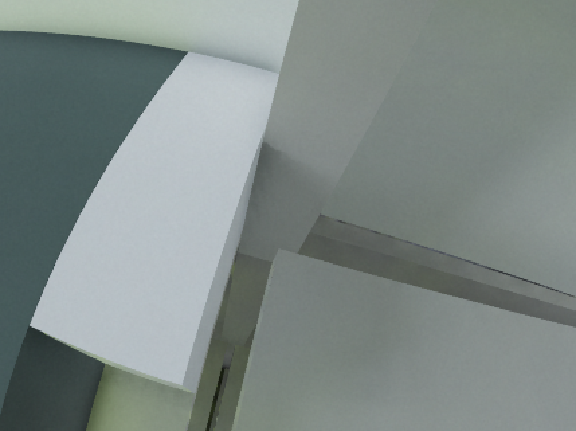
Q1. Would point 274,317 be more than 200 millimeters from the camera in this shot?
A) No
B) Yes
A1. A

Q2. Can you tell if the white block at 175,181 is closer to the camera than point 43,310?
A) No
B) Yes
A2. A

Q3. If you stretched a string from point 43,310 straight to the white block at 175,181, how long would it be?
A) 53 millimeters
B) 83 millimeters
A3. A

Q4. please estimate depth for point 314,231
A) 102 millimeters
B) 150 millimeters
C) 220 millimeters
A4. C

